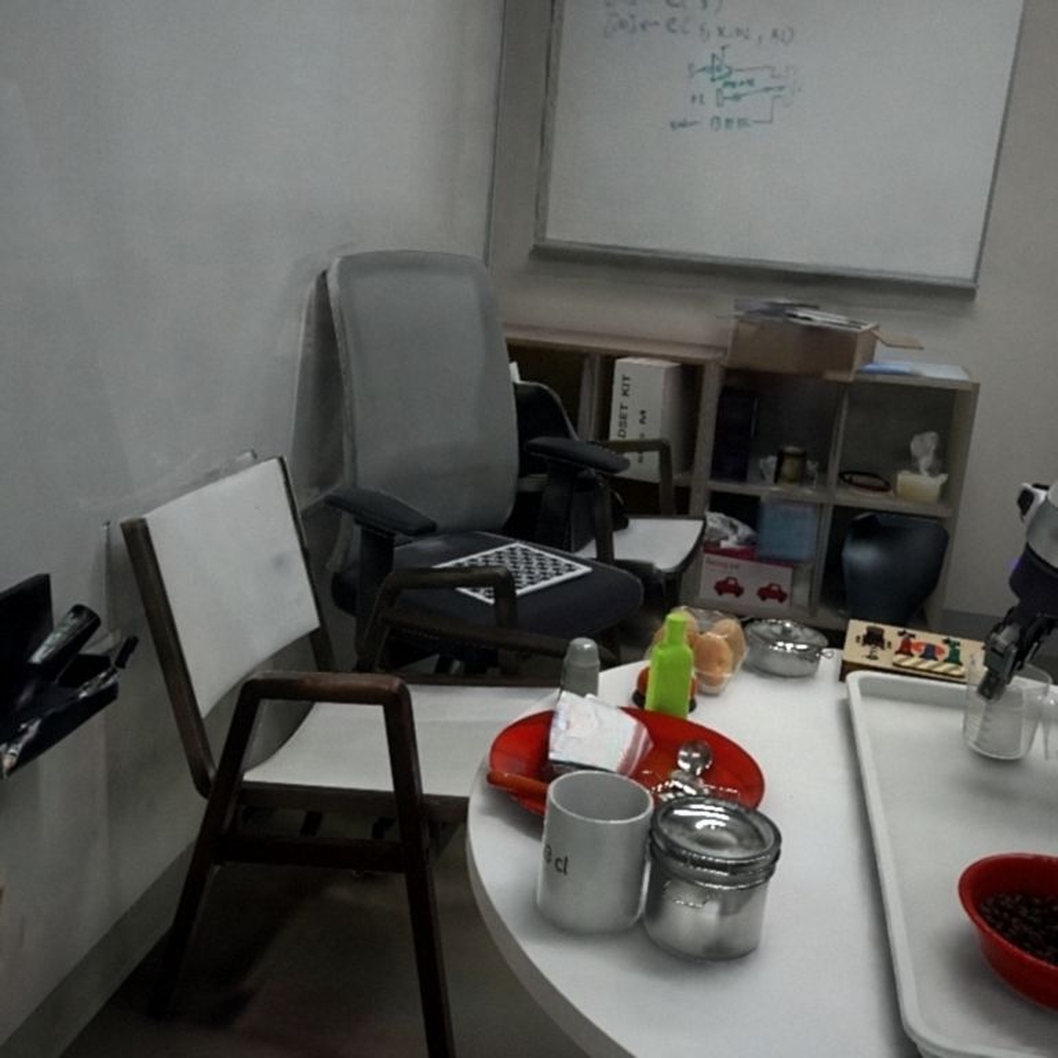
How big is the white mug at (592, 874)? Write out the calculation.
Real size: about 12.5 cm
Edge pixels: (587, 935), (602, 771)
Size in pixels = sqrt((602 - 587)^2 + (935 - 771)^2) = 165 px
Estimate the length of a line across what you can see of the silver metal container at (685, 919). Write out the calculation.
Real size: about 8.9 cm
Edge pixels: (646, 896), (764, 917)
Size in pixels = sqrt((764 - 646)^2 + (917 - 896)^2) = 120 px
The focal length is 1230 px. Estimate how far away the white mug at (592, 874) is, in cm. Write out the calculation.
Depth = focal length * real size / size in pixels = 1230 * 12.5 / 165 = 93.2 cm
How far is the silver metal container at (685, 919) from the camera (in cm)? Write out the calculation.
Depth = focal length * real size / size in pixels = 1230 * 8.9 / 120 = 91.2 cm
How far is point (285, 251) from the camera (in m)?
2.186
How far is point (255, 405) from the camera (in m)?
2.149
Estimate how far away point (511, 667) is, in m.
2.106
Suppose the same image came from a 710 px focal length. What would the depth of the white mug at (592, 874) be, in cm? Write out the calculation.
Depth = focal length * real size / size in pixels = 710 * 12.5 / 165 = 53.8 cm
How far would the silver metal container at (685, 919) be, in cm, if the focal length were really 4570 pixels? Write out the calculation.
Depth = focal length * real size / size in pixels = 4570 * 8.9 / 120 = 338.9 cm
